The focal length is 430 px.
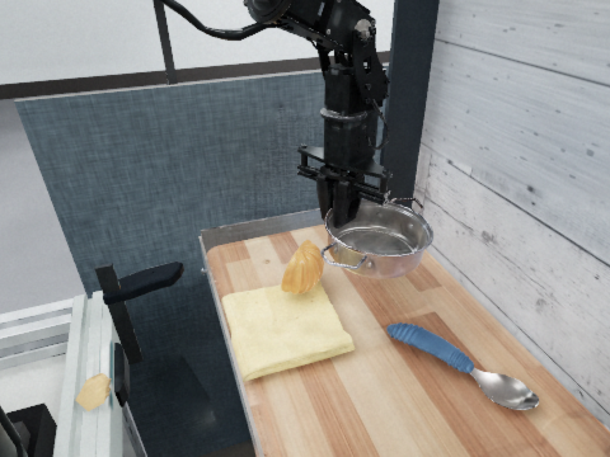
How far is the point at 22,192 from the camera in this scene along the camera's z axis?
1.81 meters

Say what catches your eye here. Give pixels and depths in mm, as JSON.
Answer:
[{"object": "orange food", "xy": [299, 276], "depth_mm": 414}, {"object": "spoon", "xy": [426, 342], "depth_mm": 371}, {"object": "silver pot", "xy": [369, 236], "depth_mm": 426}]

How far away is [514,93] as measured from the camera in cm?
34.1

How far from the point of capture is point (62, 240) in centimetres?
149.2

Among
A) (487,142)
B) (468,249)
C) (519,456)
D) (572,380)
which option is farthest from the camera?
(468,249)

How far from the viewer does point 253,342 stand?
38.5cm

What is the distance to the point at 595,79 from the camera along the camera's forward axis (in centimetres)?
27.5

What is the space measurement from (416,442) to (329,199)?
0.21m

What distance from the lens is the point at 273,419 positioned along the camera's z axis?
33.1cm

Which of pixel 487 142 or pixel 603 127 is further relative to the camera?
pixel 487 142

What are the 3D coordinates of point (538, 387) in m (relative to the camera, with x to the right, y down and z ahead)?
(0.189, 0.129, 0.348)

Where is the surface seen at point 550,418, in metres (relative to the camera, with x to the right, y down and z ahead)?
(0.186, 0.144, 0.326)

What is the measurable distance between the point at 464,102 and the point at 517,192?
0.330 ft

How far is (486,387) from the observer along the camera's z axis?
0.35 metres

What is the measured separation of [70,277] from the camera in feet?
4.33

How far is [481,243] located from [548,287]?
81mm

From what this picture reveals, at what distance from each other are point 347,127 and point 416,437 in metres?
0.24

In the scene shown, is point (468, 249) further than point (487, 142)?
Yes
